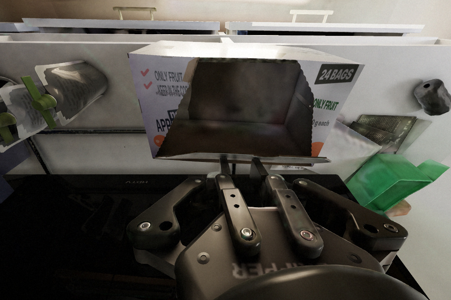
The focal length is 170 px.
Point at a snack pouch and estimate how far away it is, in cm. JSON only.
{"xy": [21, 117], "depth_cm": 25.7}
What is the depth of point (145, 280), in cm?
25.2
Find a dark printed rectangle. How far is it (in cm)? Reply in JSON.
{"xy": [372, 132], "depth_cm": 37.0}
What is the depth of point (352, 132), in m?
0.365
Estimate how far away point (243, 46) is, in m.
0.225
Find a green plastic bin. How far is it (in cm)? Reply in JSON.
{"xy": [397, 180], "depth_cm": 34.8}
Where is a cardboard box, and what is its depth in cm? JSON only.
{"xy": [277, 116], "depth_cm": 35.5}
